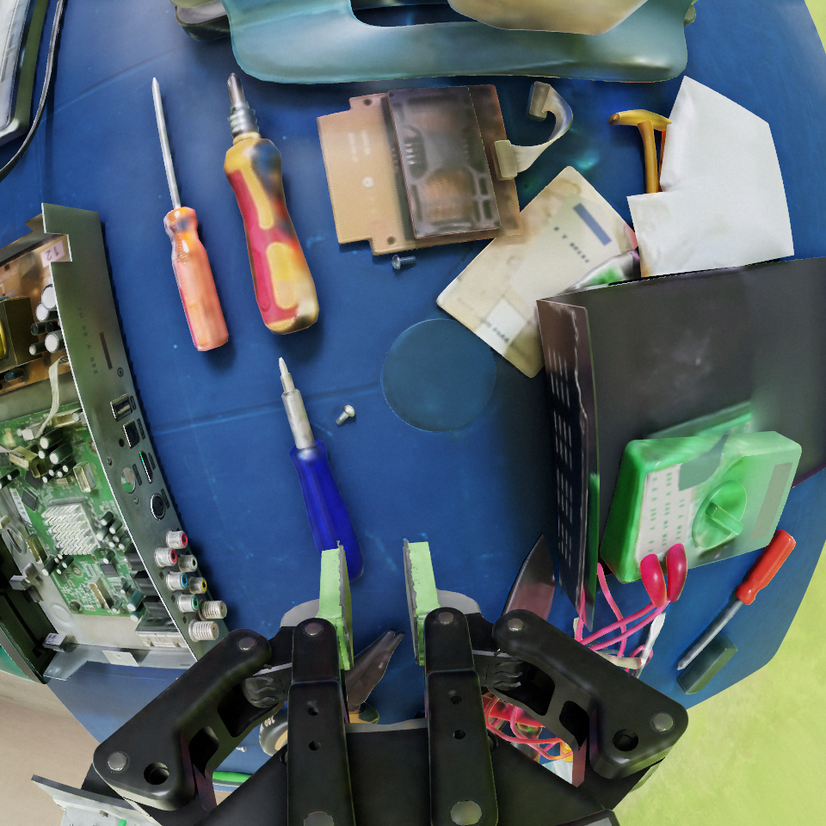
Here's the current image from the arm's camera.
| gripper-frame up/down to the cream card seen at column 494, row 295 | Up by 4 in. |
| the cream card seen at column 494, row 295 left/right of gripper | Right. |
| end effector tip to the clear lid case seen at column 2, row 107 distance | 10 in. |
